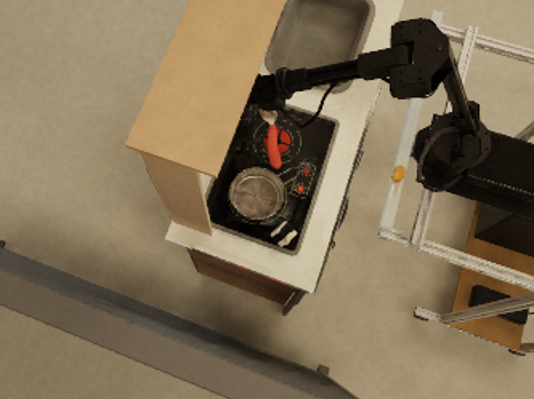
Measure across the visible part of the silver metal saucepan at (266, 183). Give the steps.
Actual size ≈ 8.3 cm
Endpoints: (246, 169), (283, 196)
Size in the image = √((283 - 246)² + (196 - 169)²) = 46 px
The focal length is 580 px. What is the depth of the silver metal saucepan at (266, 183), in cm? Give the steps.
Distance = focal length × actual size / size in the image = 580 × 8.3 / 46 = 104.7 cm
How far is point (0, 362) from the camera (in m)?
1.65
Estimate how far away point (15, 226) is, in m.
1.79
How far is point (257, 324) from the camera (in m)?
1.65
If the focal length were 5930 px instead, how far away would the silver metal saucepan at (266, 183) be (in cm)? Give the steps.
Distance = focal length × actual size / size in the image = 5930 × 8.3 / 46 = 1070.0 cm
